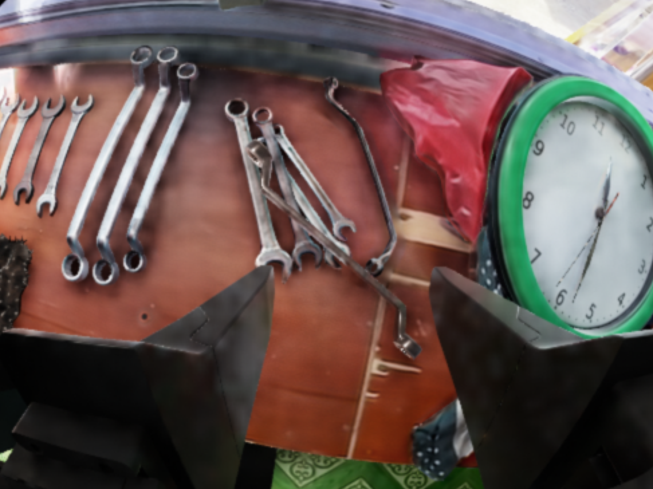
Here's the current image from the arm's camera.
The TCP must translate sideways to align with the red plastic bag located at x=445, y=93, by 0.088 metres to the right.
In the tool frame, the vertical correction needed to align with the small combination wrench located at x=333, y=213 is 0.046 metres down.
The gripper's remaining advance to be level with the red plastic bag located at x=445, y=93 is 0.193 metres.
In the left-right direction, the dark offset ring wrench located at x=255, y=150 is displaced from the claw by 0.062 metres to the left.
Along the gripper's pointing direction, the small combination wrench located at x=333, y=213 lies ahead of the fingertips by 0.192 metres.
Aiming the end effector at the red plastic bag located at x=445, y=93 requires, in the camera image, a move up.
